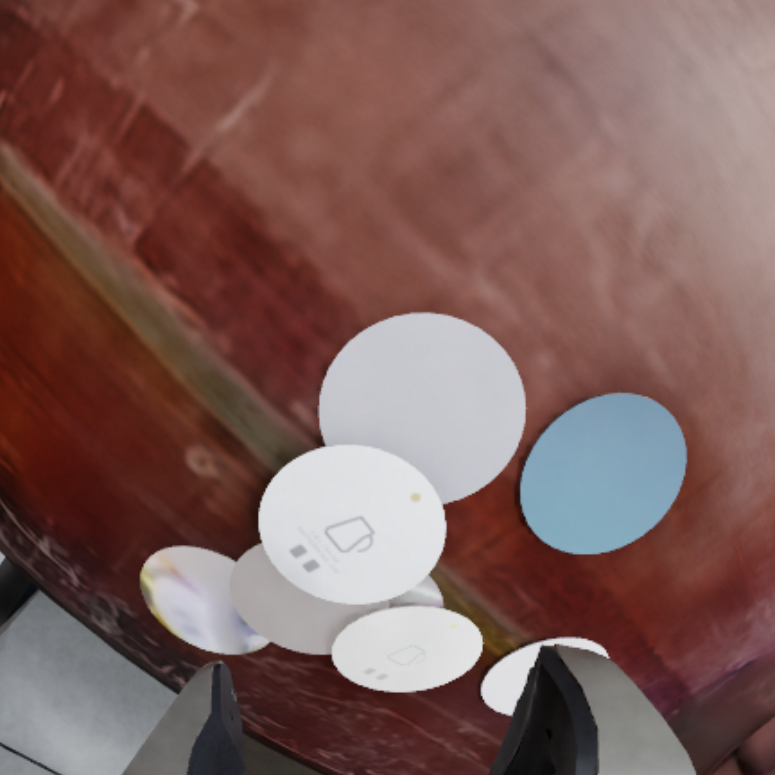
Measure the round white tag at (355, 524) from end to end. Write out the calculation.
True size ≈ 5.2 cm
Edges: (258, 524), (446, 524)
Size in pixels = 446 - 258 = 188 px
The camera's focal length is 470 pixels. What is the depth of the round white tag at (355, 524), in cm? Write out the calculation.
Distance = focal length × true size / size in pixels = 470 × 5.2 / 188 = 13.0 cm
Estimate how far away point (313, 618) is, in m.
0.148
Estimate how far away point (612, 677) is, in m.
0.058
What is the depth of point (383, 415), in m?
0.118
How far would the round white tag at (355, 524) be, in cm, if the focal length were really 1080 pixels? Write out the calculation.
Distance = focal length × true size / size in pixels = 1080 × 5.2 / 188 = 29.9 cm
